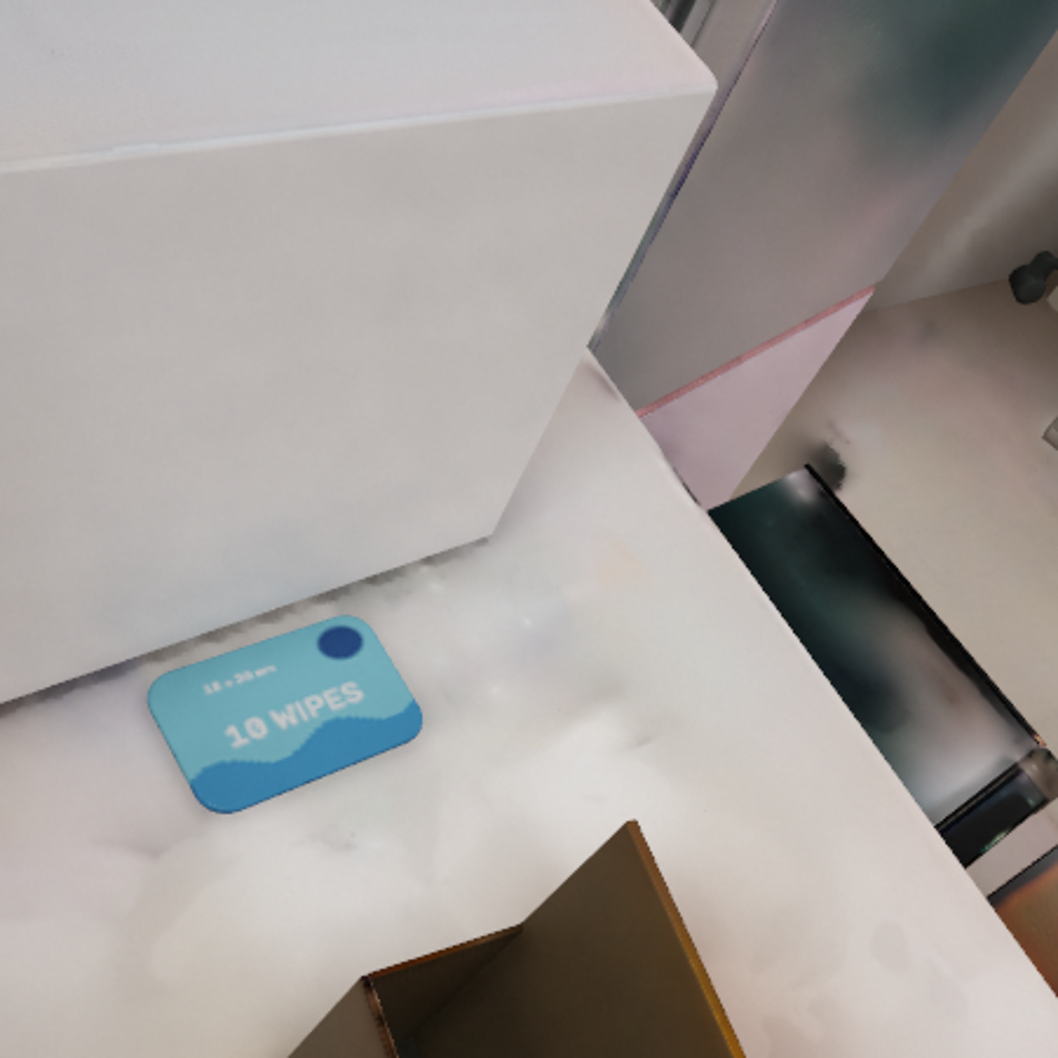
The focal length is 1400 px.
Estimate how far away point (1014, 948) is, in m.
0.618
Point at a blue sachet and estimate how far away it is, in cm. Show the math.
Position in the image: (212, 707)
Opposite edges: (171, 754), (393, 664)
Size in the image = √((393 - 171)² + (754 - 664)²) = 240 px
True size ≈ 9.4 cm
Distance = focal length × true size / size in the image = 1400 × 9.4 / 240 = 54.8 cm
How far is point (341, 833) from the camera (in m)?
0.523
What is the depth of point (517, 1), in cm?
42.0
